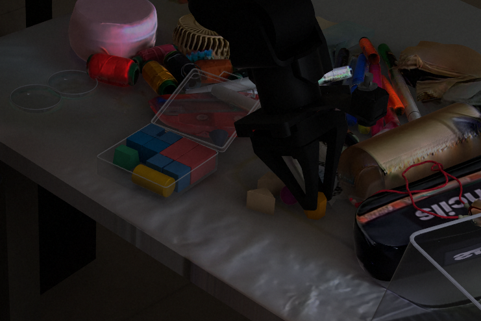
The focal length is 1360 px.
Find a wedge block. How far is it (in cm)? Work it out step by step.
Pixel: (266, 203)
Edges: (246, 199), (275, 201)
Apparent size = sqrt((275 - 246)^2 + (201 - 199)^2) = 29 px
True size ≈ 2.9 cm
Distance = focal length * true size / apparent size = 1360 * 2.9 / 29 = 136.0 cm
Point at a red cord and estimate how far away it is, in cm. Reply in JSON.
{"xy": [476, 206], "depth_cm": 123.0}
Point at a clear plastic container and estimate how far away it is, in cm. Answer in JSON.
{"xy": [216, 102], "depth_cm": 138.8}
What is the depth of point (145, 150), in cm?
132.8
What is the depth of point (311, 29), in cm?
124.0
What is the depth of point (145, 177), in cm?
128.9
